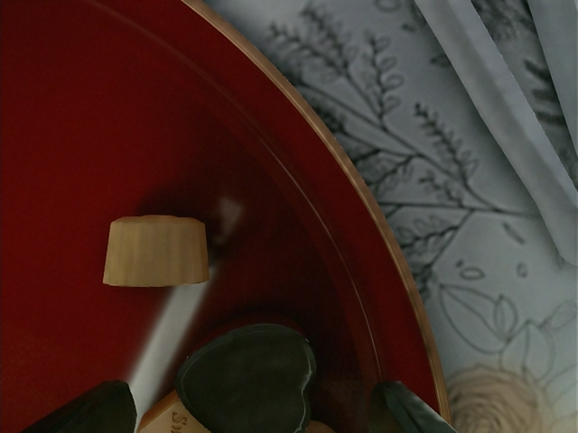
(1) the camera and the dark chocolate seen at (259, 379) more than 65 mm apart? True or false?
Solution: true
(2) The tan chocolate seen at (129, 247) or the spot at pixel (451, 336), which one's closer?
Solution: the tan chocolate seen at (129, 247)
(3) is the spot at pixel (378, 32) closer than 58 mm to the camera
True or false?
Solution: false
